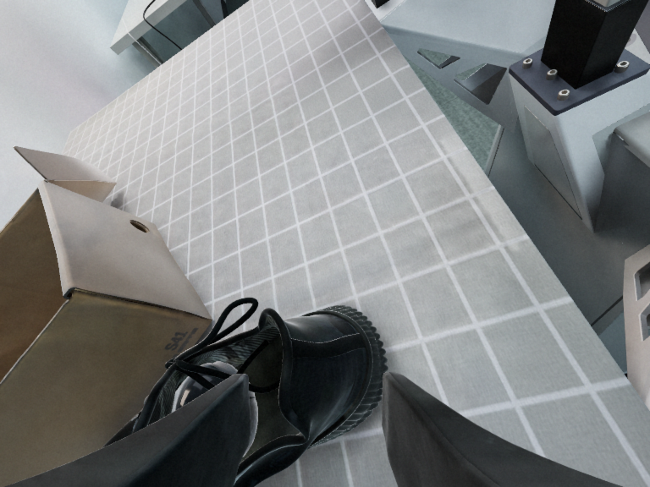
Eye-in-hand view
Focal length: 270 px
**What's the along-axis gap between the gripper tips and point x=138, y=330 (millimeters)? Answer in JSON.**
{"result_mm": 129}

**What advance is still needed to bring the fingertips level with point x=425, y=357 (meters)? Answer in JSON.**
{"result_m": 0.097}

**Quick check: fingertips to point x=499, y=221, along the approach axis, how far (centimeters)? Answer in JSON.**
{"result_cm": 11.4}

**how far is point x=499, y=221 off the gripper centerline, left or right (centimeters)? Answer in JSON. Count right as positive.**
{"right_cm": 13.7}

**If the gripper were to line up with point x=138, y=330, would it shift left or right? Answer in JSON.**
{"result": "left"}

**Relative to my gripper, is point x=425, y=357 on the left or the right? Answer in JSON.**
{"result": "right"}

